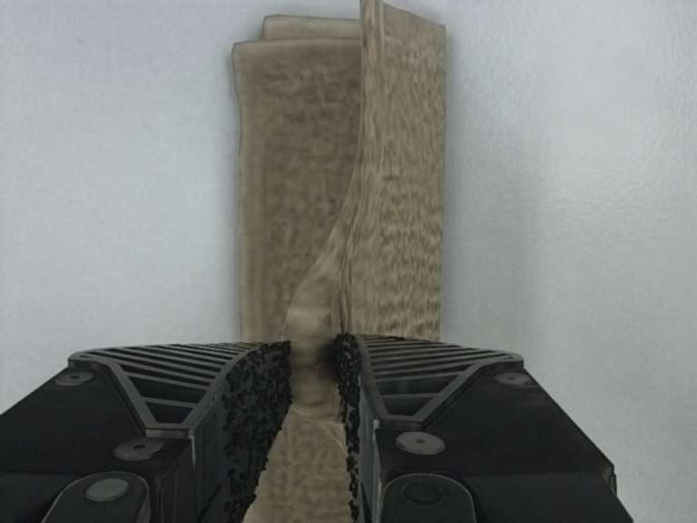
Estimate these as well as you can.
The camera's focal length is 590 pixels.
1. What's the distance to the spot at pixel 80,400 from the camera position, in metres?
0.076m
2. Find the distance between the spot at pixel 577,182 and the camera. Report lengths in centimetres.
22.7cm
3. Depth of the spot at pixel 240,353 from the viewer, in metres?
0.096m
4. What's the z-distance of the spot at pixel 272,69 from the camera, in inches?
8.3in
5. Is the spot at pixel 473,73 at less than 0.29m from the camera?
yes
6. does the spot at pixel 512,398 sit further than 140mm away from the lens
no
